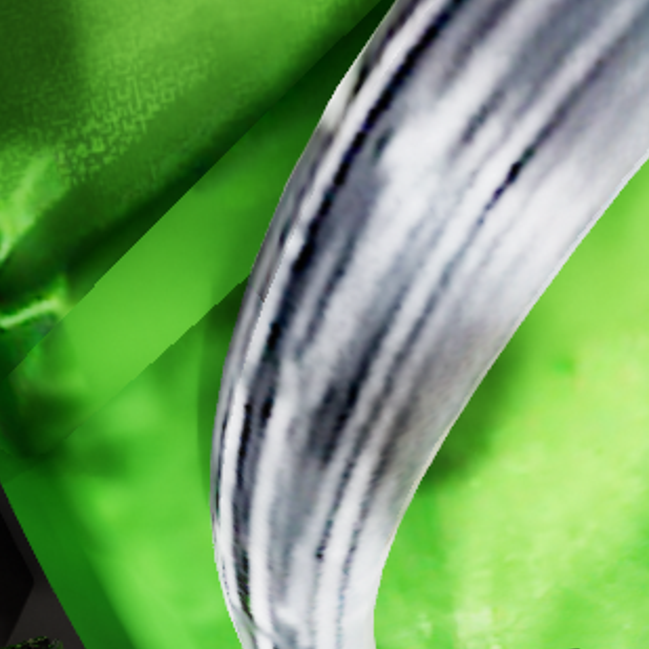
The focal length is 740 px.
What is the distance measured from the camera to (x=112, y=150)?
0.144 metres

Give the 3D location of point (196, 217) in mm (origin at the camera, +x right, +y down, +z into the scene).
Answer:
(-26, -21, 148)

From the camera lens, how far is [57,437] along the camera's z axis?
0.179 meters

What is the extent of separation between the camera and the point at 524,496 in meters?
0.183

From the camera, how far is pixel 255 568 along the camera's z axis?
0.155m

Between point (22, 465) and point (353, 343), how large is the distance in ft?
0.358

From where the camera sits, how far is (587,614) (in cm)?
20.6

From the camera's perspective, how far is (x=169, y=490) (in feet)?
0.607

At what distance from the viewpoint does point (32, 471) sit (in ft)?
0.608

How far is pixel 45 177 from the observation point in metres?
0.147

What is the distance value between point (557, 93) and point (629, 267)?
62 mm

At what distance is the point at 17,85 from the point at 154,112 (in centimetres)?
3.1

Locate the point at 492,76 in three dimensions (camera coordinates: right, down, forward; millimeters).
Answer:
(26, -37, 105)

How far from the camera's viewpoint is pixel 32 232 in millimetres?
153

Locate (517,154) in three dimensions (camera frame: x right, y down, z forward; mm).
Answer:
(30, -26, 110)
